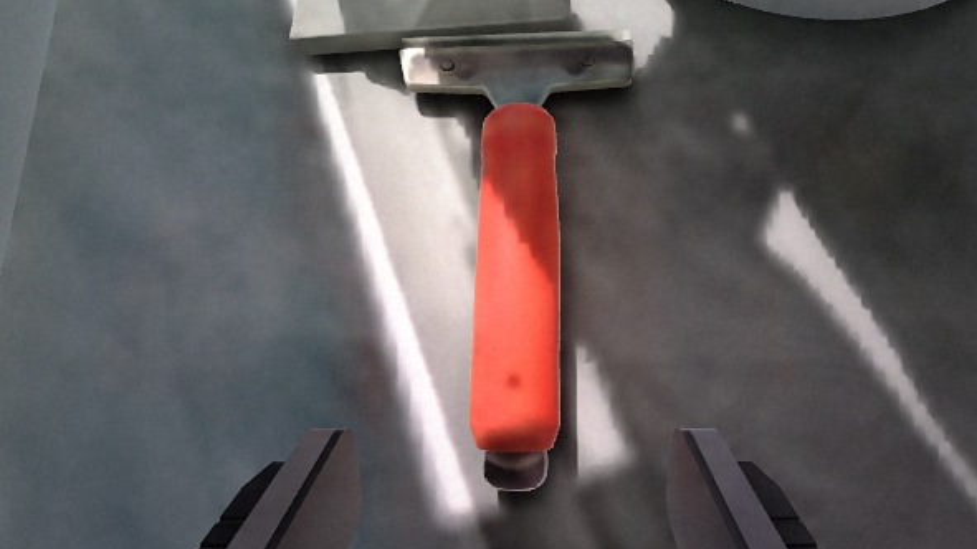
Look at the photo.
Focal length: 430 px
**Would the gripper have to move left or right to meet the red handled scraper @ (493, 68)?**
left

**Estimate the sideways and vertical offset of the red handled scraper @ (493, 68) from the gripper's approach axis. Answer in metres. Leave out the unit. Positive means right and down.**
-0.013, -0.079

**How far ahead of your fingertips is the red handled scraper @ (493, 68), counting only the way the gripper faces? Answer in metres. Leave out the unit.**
0.134

